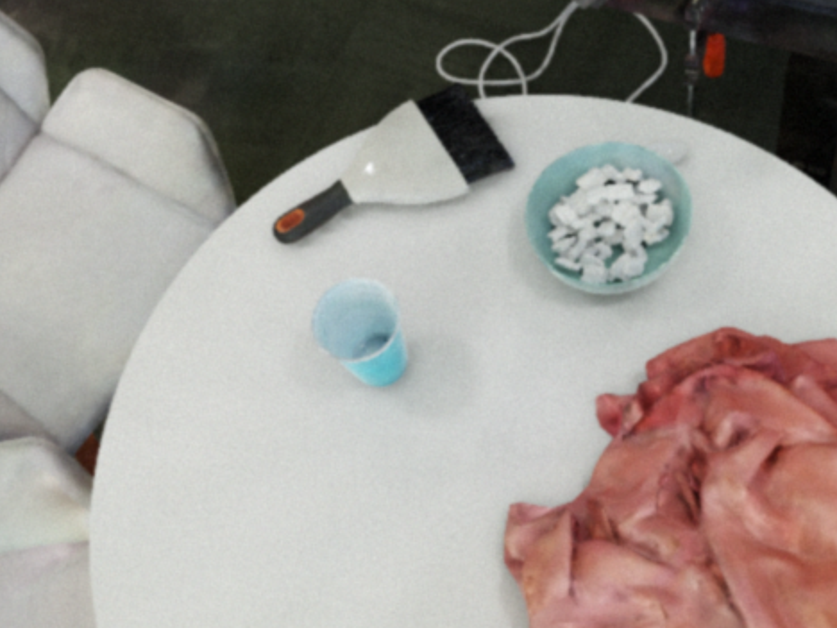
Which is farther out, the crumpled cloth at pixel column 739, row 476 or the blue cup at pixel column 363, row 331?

The blue cup

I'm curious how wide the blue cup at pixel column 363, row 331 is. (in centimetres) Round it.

9 centimetres

